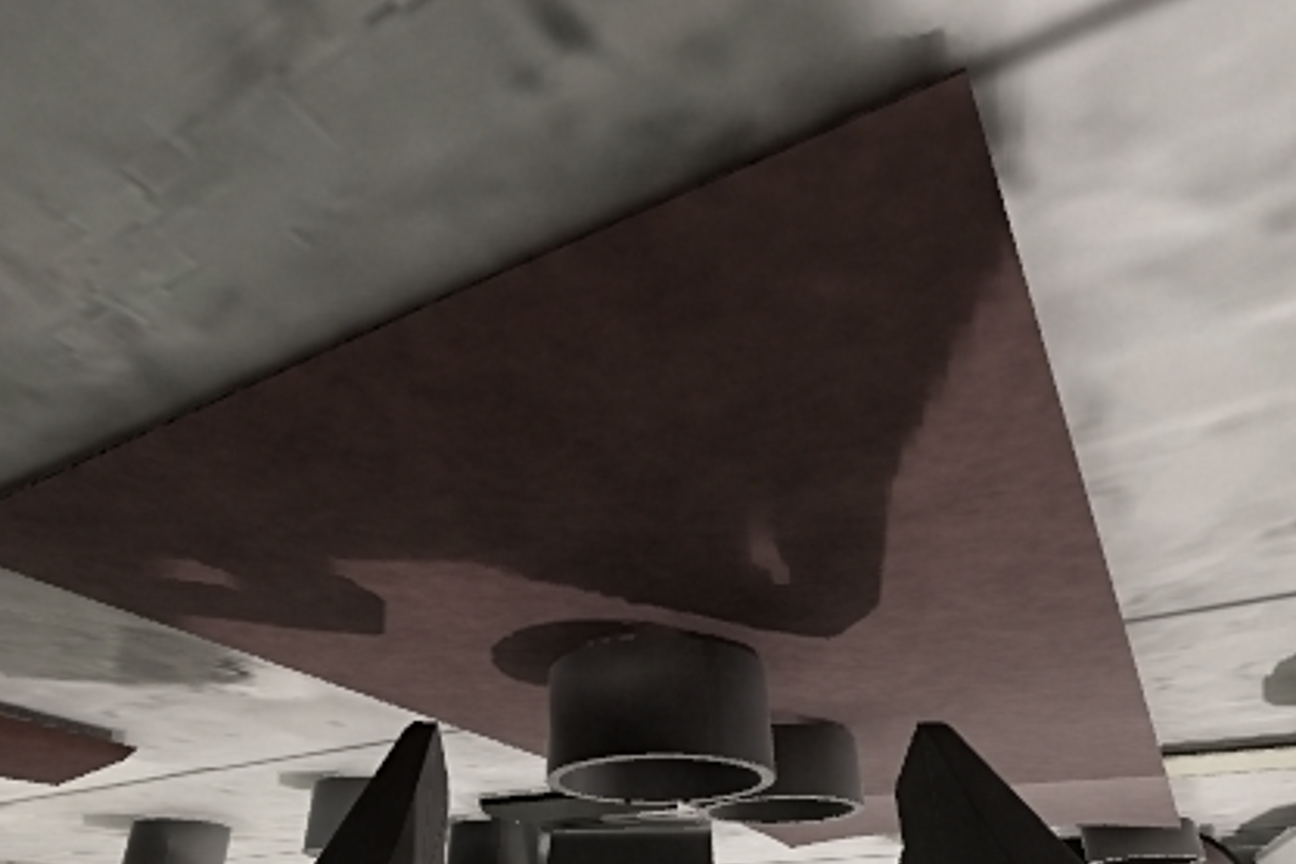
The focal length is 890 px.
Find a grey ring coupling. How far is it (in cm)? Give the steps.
Location: (703, 703)
Edges: (547, 721), (770, 721)
Size in pixels = 770 - 547 = 223 px
True size ~ 2.8 cm
Distance from the camera = focal length * true size / size in pixels = 890 * 2.8 / 223 = 11.2 cm
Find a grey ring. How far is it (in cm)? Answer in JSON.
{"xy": [172, 862], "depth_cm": 22.7}
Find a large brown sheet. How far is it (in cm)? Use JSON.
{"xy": [492, 486], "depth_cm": 8.0}
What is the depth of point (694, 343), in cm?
6.2
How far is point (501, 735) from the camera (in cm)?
15.3
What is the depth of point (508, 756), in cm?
17.5
